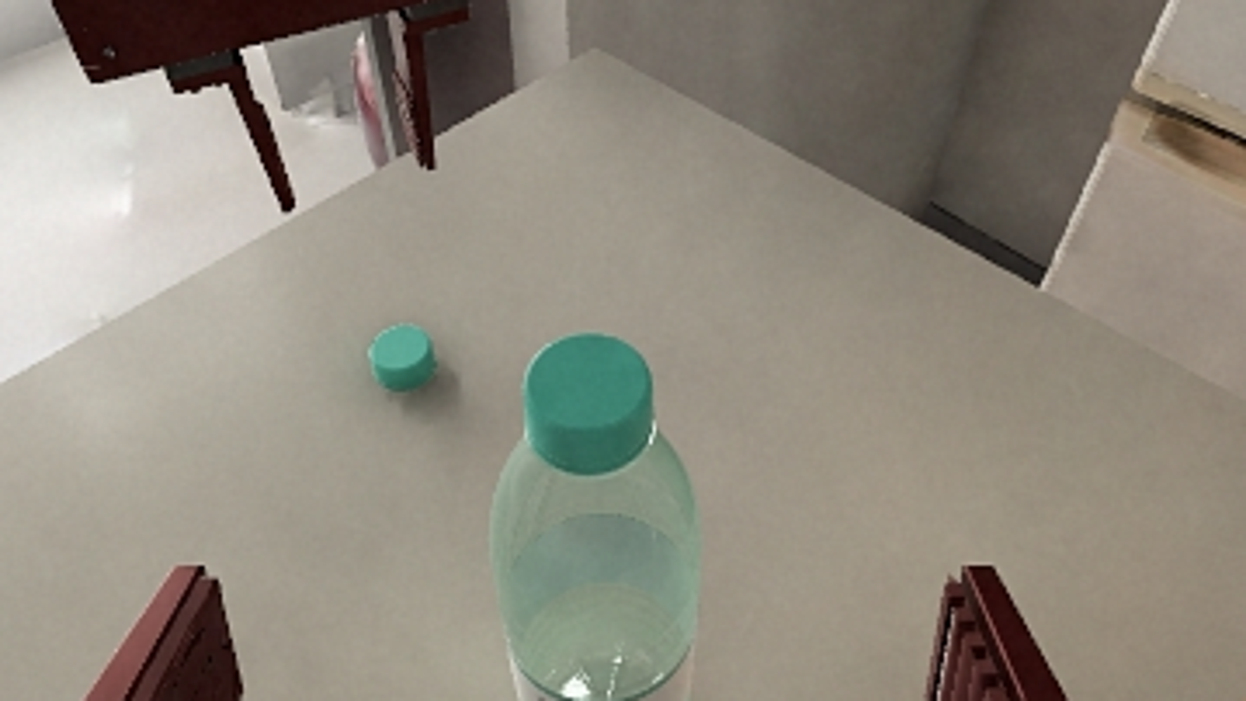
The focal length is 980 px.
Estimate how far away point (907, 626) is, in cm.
42.1
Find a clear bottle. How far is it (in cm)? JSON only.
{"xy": [605, 636], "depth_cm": 26.9}
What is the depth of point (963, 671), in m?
0.117
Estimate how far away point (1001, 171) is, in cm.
150.7
